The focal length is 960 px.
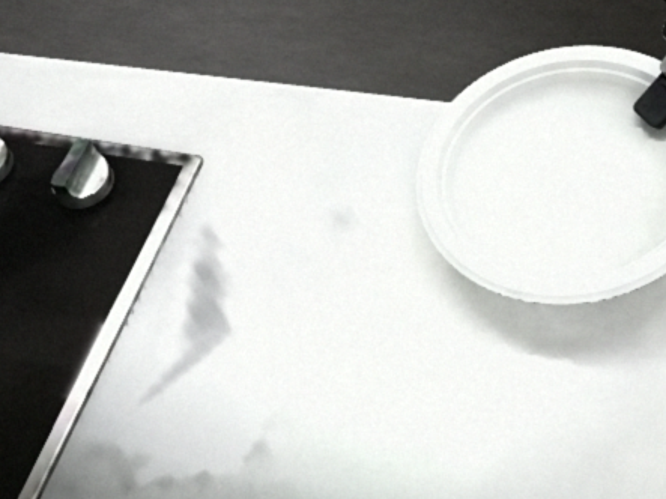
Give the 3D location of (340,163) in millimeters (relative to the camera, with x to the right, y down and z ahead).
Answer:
(5, -56, 620)

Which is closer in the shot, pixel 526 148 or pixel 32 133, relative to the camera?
pixel 526 148

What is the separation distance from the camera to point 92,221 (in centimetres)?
62.5

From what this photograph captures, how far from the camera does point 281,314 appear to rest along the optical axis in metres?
0.565

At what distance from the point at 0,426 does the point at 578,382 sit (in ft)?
1.052

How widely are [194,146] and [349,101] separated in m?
0.109

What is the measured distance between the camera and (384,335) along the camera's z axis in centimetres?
54.5

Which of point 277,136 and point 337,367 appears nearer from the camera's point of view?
point 337,367

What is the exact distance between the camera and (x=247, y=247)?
597 millimetres

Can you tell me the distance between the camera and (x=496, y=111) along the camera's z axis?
1.910ft

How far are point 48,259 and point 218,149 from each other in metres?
0.129

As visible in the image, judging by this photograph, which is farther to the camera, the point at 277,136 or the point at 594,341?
the point at 277,136

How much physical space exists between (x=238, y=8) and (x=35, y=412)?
1615 mm

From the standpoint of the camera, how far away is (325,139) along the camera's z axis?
0.634m

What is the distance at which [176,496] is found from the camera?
1.693ft

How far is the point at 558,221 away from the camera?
1.755 feet

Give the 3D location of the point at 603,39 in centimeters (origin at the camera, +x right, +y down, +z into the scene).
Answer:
(52.3, -40.5, 180.9)
